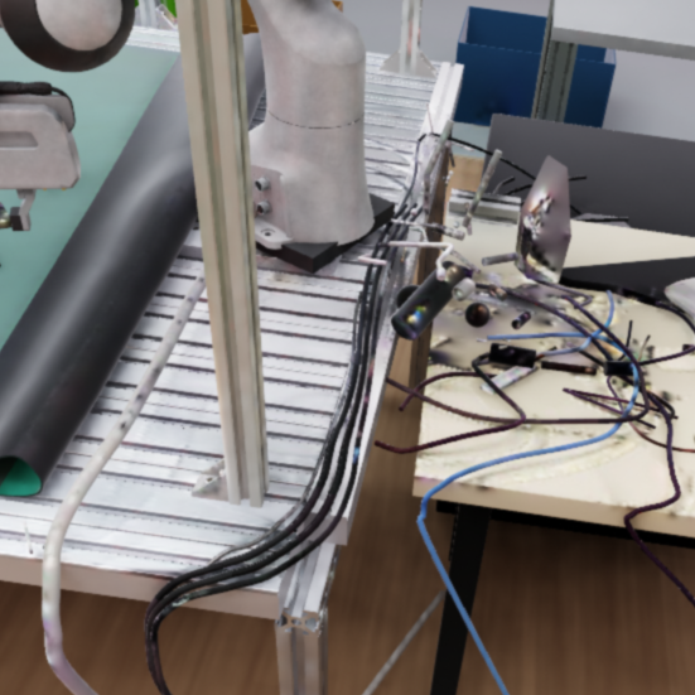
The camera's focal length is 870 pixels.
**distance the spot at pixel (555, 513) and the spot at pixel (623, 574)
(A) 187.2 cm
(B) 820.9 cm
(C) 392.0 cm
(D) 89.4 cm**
(D)

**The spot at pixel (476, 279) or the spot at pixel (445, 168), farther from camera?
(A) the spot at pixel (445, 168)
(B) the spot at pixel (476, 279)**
(A)

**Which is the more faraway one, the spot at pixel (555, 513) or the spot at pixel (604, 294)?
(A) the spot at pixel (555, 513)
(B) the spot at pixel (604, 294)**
(B)

